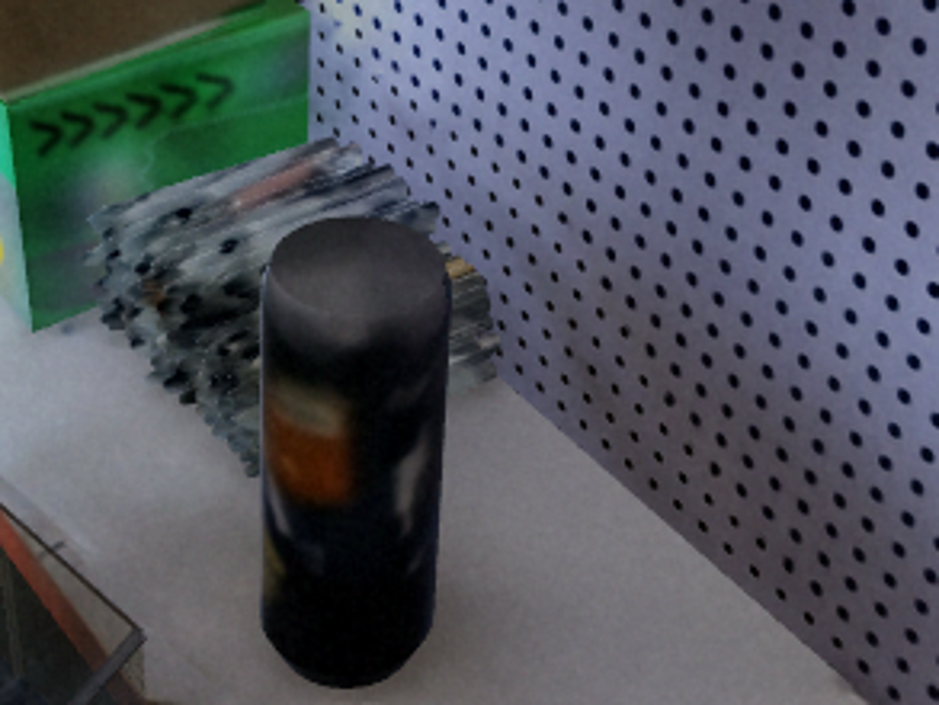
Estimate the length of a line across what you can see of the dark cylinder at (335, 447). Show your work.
Real size ≈ 6.6 cm
Endpoints: (259, 447), (442, 447)
Size in the image = 442 - 259 = 183 px
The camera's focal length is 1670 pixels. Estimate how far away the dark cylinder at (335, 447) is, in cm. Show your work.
Distance = focal length · real size / size in the image = 1670 · 6.6 / 183 = 60.2 cm
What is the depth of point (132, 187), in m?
0.823
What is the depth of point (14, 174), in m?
0.769
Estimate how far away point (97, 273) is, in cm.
83.3
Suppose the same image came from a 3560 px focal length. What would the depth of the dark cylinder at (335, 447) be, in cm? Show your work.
Distance = focal length · real size / size in the image = 3560 · 6.6 / 183 = 128.4 cm
